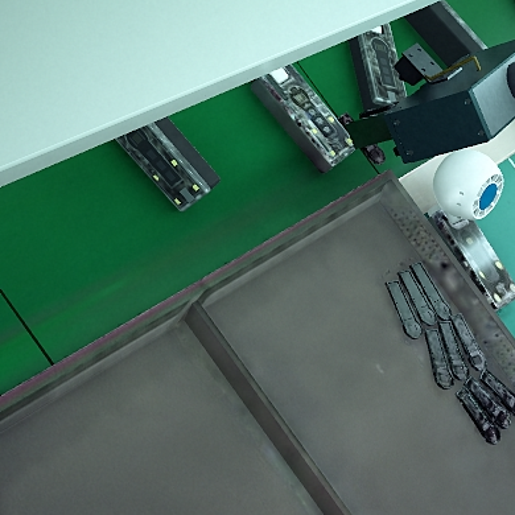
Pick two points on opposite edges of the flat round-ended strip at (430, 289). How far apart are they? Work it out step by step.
Real size: about 6.0 cm
Opposite edges: (415, 262), (448, 320)
Size in pixels = sqrt((448 - 415)^2 + (320 - 262)^2) = 67 px
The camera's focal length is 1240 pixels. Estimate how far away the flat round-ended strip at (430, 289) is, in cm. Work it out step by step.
Distance from the camera = focal length * real size / size in pixels = 1240 * 6.0 / 67 = 111.0 cm
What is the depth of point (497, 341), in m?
1.12
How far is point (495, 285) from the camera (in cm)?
114.6
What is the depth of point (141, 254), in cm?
95.7
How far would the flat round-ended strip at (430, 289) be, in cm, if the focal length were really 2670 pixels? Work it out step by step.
Distance from the camera = focal length * real size / size in pixels = 2670 * 6.0 / 67 = 239.1 cm
